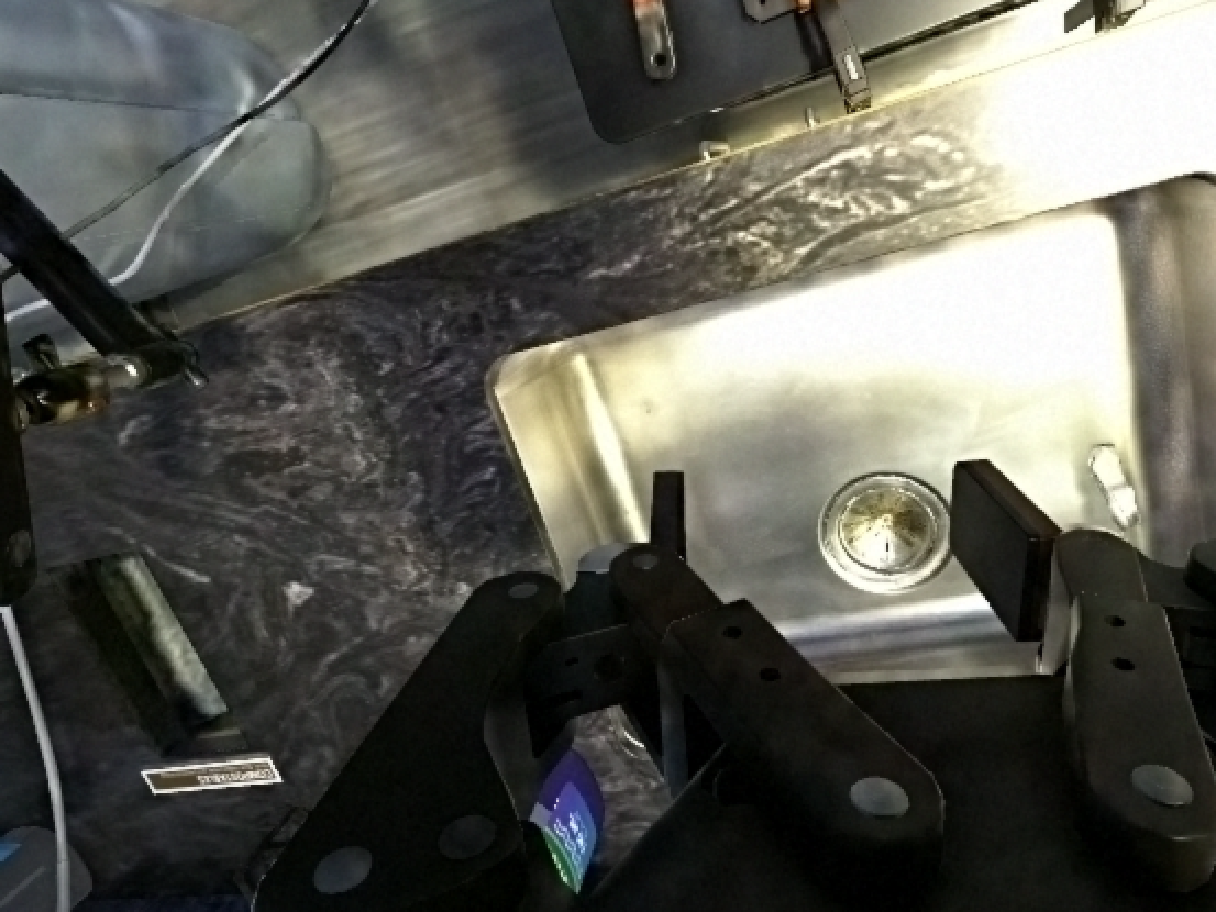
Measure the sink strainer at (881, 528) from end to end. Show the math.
Real size ≈ 8.7 cm
Edges: (842, 528), (934, 528)
Size in the image = 934 - 842 = 92 px
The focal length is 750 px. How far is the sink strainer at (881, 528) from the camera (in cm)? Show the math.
Distance = focal length × real size / size in the image = 750 × 8.7 / 92 = 70.9 cm
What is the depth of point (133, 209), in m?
1.039
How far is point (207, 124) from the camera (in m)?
1.175
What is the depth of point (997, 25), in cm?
116.3
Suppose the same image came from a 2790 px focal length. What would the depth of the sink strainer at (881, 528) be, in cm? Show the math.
Distance = focal length × real size / size in the image = 2790 × 8.7 / 92 = 263.8 cm
